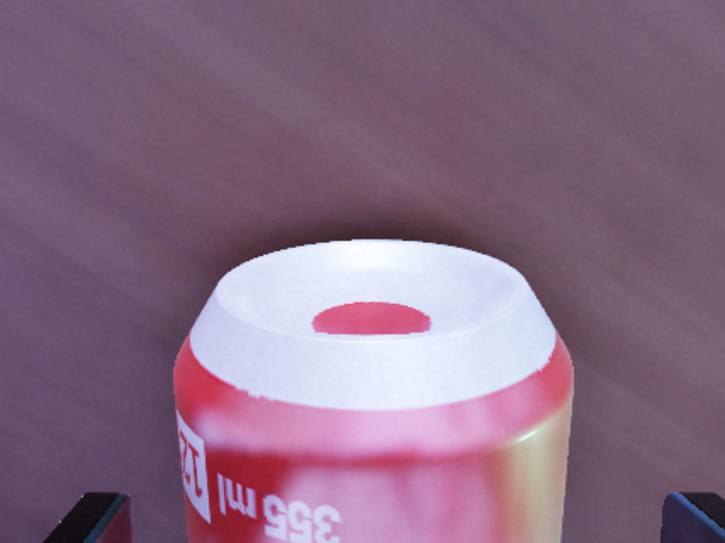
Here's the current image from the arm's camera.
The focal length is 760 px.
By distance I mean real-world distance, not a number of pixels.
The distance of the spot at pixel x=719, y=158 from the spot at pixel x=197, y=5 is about 11 centimetres.
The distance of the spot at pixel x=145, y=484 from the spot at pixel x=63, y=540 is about 7 centimetres.
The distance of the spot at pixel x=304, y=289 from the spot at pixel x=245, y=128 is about 4 centimetres.
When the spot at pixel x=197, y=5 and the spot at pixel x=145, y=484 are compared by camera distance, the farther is the spot at pixel x=145, y=484.
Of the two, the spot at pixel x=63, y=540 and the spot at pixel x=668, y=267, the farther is the spot at pixel x=668, y=267.
